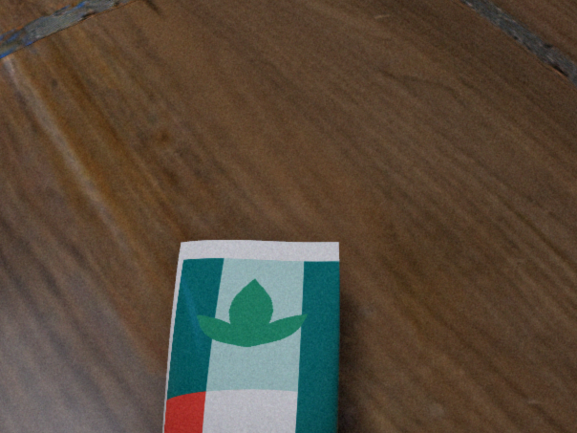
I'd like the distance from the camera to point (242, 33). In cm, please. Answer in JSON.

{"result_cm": 30.6}

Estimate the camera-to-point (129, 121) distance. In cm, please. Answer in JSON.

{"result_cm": 26.6}

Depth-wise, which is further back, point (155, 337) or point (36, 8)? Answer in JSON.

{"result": "point (36, 8)"}

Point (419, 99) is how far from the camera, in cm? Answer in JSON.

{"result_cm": 28.5}

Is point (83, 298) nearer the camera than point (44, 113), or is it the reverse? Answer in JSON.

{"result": "point (83, 298)"}

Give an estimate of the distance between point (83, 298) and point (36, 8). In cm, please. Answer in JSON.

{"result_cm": 19.4}

